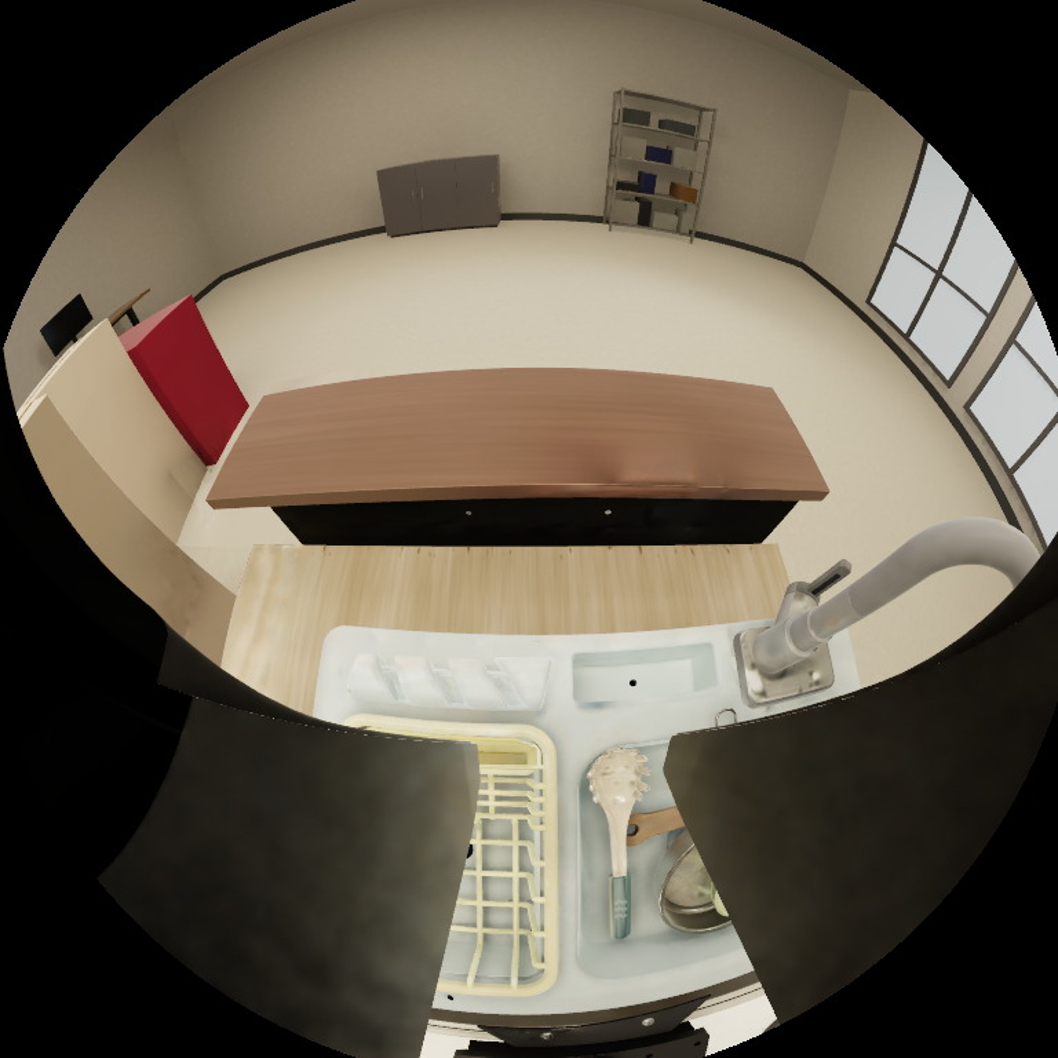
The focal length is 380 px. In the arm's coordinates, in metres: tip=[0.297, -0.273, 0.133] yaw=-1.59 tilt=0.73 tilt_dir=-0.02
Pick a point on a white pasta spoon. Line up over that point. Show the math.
White pasta spoon: at (616, 774)
Spot straight below the gripper: (546, 749)
Gap right in the picture ≈ 0.045 m
Gap up in the picture ≈ -0.020 m
Picture right, in the arm's axes = (cos(yaw), sin(yaw)) = (cos(-1.59), sin(-1.59)) = (-0.019, -1.000)
Picture up, in the arm's axes = (-sin(yaw), cos(yaw)) = (1.000, -0.019)
Move = gap right * picture right + gap up * picture up = 0.045 * (-0.019, -1.000) + (-0.020) * (1.000, -0.019) = (-0.021, -0.045) m
Target = tip + move = (0.297, -0.273) + (-0.021, -0.045) = (0.276, -0.318) m
Distance to move = sqrt((-0.021)^2 + (-0.045)^2) = 0.050 m
Already lined up (within 0.02 m)? 0.050 >= 0.02, so no
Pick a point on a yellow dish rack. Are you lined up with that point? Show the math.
Yellow dish rack: at (503, 758)
Spot straight below the gripper: (546, 749)
Gap right in the picture ≈ -0.026 m
Gap up in the picture ≈ -0.007 m
Picture right, in the arm's axes = (cos(yaw), sin(yaw)) = (cos(-1.59), sin(-1.59)) = (-0.019, -1.000)
Picture up, in the arm's axes = (-sin(yaw), cos(yaw)) = (1.000, -0.019)
Move = gap right * picture right + gap up * picture up = -0.026 * (-0.019, -1.000) + (-0.007) * (1.000, -0.019) = (-0.007, 0.026) m
Target = tip + move = (0.297, -0.273) + (-0.007, 0.026) = (0.290, -0.247) m
Distance to move = sqrt((-0.007)^2 + 0.026^2) = 0.027 m
Lined up (within 0.02 m)? 0.027 >= 0.02, so no
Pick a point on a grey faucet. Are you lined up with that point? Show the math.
Grey faucet: at (951, 548)
Spot straight below the gripper: (546, 749)
Gap right in the picture ≈ 0.146 m
Gap up in the picture ≈ 0.040 m
Picture right, in the arm's axes = (cos(yaw), sin(yaw)) = (cos(-1.59), sin(-1.59)) = (-0.019, -1.000)
Picture up, in the arm's axes = (-sin(yaw), cos(yaw)) = (1.000, -0.019)
Move = gap right * picture right + gap up * picture up = 0.146 * (-0.019, -1.000) + 0.040 * (1.000, -0.019) = (0.037, -0.147) m
Target = tip + move = (0.297, -0.273) + (0.037, -0.147) = (0.334, -0.420) m
Distance to move = sqrt(0.037^2 + (-0.147)^2) = 0.152 m
Lined up (within 0.02 m)? 0.152 >= 0.02, so no
